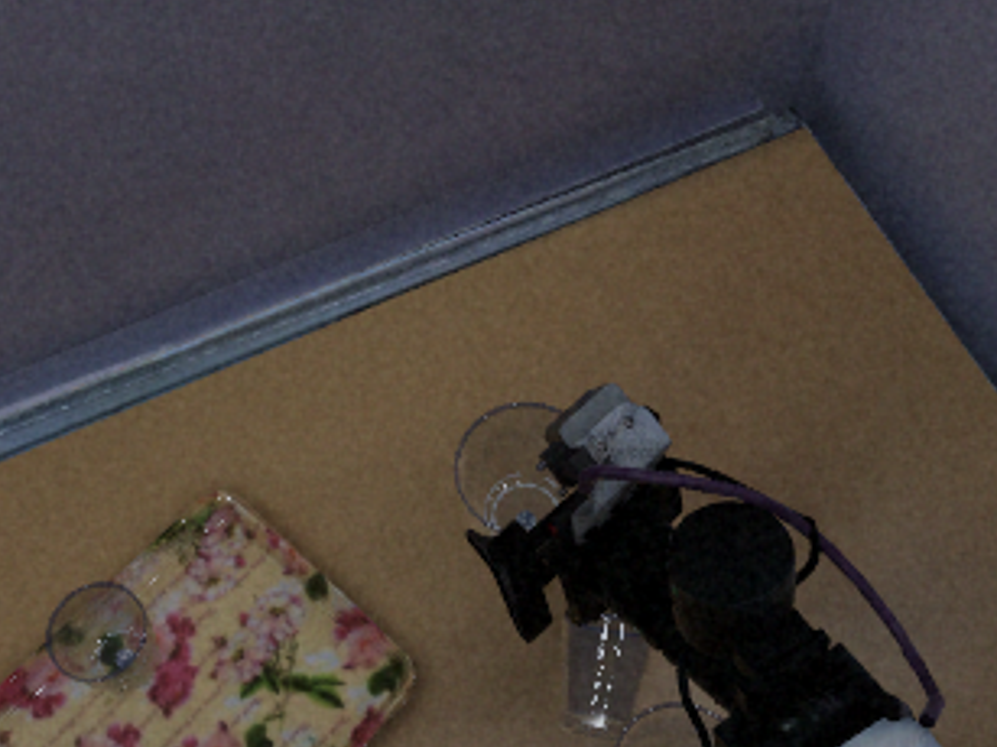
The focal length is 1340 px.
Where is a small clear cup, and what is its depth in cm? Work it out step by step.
Pixel: (102, 641)
Edges: (82, 588), (118, 694)
Size in pixels = sqrt((118 - 82)^2 + (694 - 588)^2) = 112 px
Real size: about 7.3 cm
Distance from the camera = focal length * real size / size in pixels = 1340 * 7.3 / 112 = 87.3 cm
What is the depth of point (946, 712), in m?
0.884
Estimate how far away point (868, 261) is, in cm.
104.4
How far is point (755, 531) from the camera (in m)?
0.631
